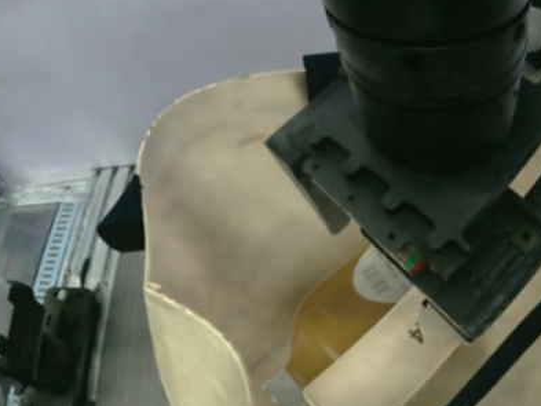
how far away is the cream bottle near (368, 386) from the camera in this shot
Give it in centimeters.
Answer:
22.7
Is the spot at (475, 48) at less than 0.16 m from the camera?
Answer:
yes
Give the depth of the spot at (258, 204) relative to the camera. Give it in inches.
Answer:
12.1
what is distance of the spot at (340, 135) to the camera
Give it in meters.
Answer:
0.140
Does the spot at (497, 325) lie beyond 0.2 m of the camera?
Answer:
yes
